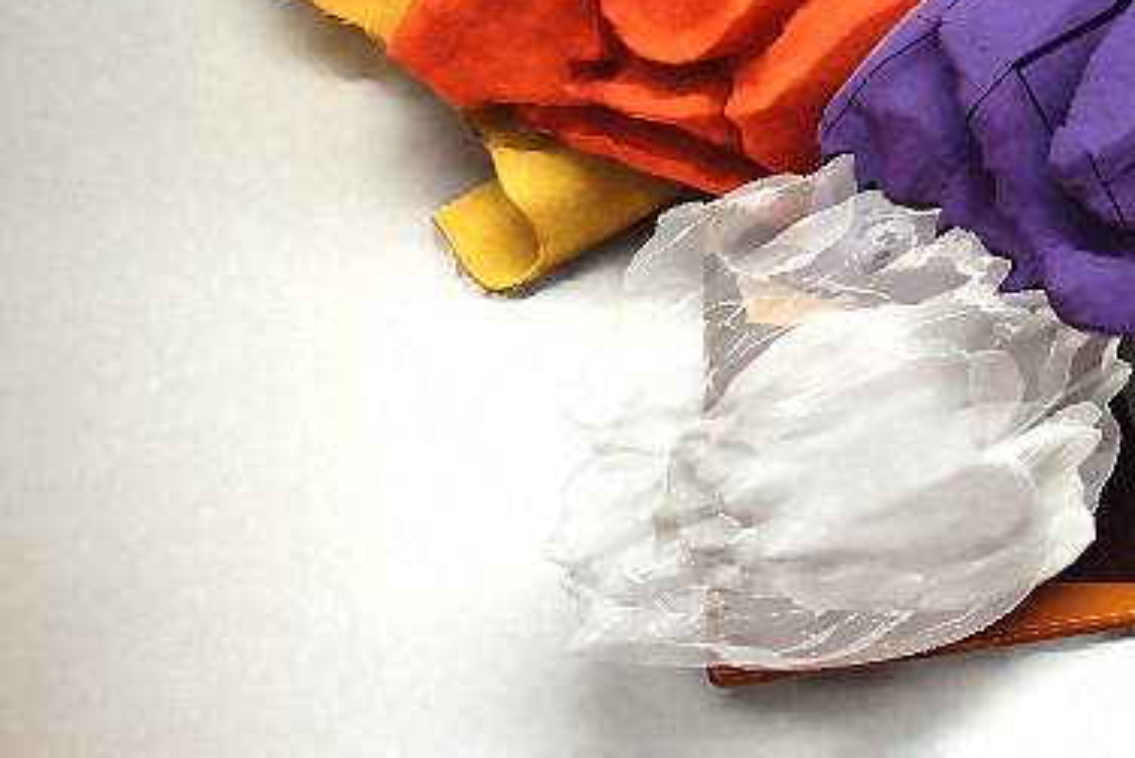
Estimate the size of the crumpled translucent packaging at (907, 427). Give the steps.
True span ≈ 14.6 cm
Edges: (573, 390), (1119, 452)
Apparent span = √((1119 - 573)² + (452 - 390)²) = 550 px
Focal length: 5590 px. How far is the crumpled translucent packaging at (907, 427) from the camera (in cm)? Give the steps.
Depth = focal length × true span / apparent span = 5590 × 14.6 / 550 = 148.4 cm
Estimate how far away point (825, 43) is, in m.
1.488
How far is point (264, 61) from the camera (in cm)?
160.0
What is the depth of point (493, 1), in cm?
152.9
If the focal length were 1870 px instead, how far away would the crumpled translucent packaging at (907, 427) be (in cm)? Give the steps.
Depth = focal length × true span / apparent span = 1870 × 14.6 / 550 = 49.6 cm
